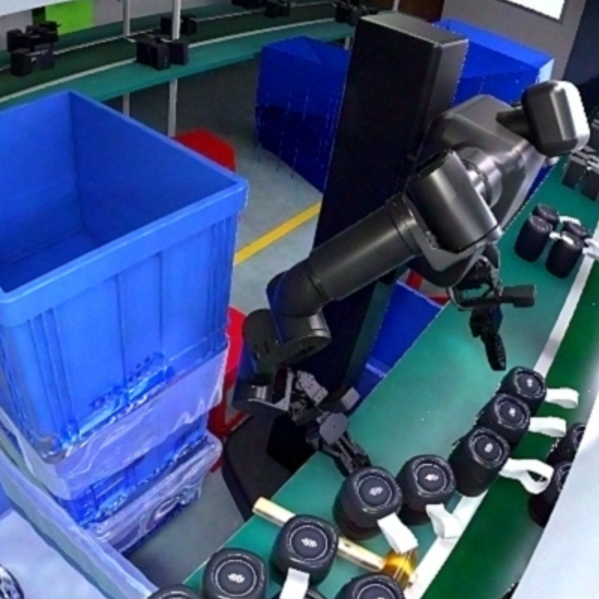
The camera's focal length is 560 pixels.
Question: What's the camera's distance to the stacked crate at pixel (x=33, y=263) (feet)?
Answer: 4.4 feet.

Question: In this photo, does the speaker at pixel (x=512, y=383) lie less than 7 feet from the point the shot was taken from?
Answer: Yes.

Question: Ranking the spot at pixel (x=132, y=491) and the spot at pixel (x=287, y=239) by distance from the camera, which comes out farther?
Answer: The spot at pixel (x=287, y=239).

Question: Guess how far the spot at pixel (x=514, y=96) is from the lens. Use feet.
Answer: 8.0 feet.

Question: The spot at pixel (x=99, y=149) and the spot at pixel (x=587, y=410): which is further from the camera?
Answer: The spot at pixel (x=587, y=410).

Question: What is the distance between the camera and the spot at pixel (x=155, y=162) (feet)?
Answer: 3.6 feet.

